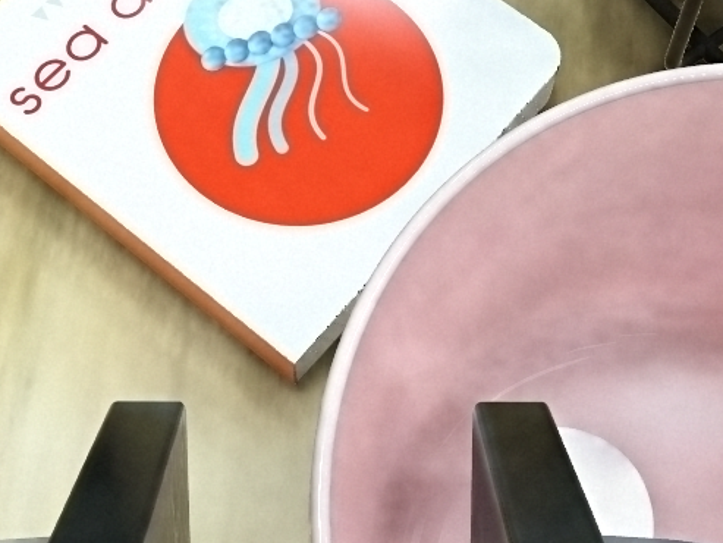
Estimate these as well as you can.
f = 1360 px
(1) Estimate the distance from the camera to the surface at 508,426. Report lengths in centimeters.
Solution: 12.6 cm
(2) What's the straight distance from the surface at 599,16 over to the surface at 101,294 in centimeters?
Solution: 12.4 cm
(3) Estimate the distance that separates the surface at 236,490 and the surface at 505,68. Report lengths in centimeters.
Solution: 10.1 cm
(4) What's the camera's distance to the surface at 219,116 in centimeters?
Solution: 27.5 cm
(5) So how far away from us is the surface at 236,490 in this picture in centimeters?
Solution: 25.9 cm
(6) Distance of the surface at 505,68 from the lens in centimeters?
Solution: 28.0 cm
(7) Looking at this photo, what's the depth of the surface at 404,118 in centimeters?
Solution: 27.5 cm
